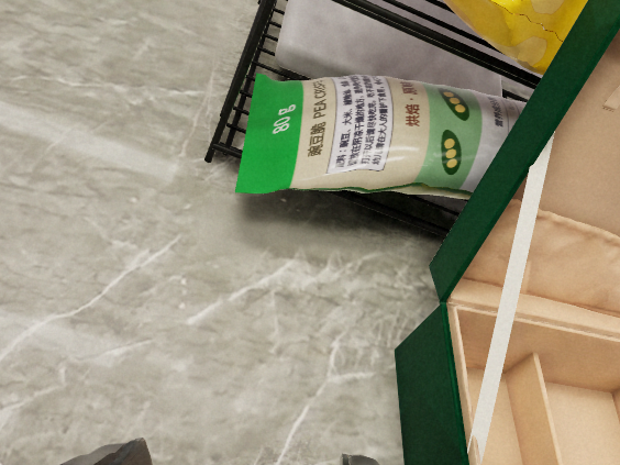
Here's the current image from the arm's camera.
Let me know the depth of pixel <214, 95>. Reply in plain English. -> The depth of pixel <214, 95> is 50.6 centimeters.
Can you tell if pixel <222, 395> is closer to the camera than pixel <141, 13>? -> Yes
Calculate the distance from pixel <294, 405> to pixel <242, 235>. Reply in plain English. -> The estimated distance from pixel <242, 235> to pixel <294, 405> is 11.1 centimeters.
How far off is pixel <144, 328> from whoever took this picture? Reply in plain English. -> Relative to the camera, pixel <144, 328> sits at a depth of 38.2 centimeters.
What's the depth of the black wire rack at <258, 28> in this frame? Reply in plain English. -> The depth at the black wire rack at <258, 28> is 39.0 centimeters.
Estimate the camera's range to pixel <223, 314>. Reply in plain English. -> From where the picture was taken, pixel <223, 314> is about 40.4 centimeters away.
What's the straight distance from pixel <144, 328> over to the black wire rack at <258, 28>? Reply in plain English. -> The segment joining pixel <144, 328> and the black wire rack at <258, 28> has a length of 17.0 centimeters.
